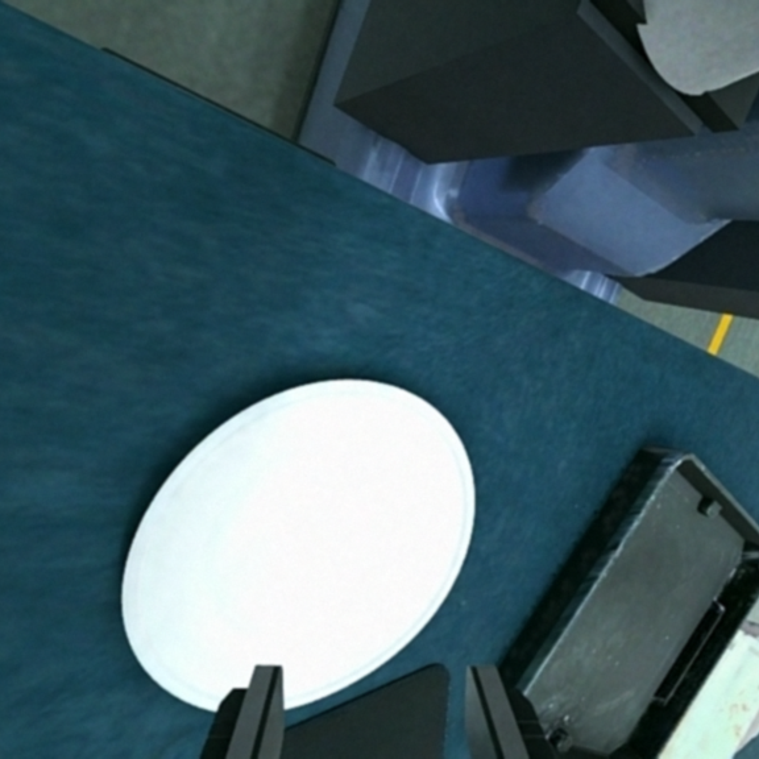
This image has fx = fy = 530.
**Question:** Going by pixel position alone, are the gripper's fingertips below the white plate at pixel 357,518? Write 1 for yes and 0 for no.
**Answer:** 1.

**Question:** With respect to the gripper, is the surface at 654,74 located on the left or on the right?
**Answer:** It's right for the surface at 654,74.

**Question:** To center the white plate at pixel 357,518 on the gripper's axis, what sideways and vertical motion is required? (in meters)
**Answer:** The in-plane displacement from the gripper axis to the white plate at pixel 357,518 amounts to 0.007 m to the left and 0.034 m down.

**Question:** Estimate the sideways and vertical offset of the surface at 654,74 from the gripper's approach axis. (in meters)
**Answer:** To center the surface at 654,74 on the tool axis, the gripper moves 0.182 m to the right and 0.239 m up.

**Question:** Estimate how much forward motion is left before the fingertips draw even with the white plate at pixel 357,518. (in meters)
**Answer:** Estimated 0.186 m.

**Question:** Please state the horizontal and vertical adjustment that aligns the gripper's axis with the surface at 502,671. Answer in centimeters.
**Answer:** The sideways and vertical offset from the gripper's axis to the surface at 502,671 is 10.9 cm to the right and 20.1 cm down.

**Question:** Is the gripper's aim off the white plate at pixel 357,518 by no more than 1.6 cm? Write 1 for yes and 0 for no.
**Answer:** 0

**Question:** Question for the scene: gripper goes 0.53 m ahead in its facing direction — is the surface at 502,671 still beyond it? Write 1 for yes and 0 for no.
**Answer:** 0

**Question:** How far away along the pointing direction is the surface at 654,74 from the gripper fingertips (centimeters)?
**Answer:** About 24.9 cm along the axis.

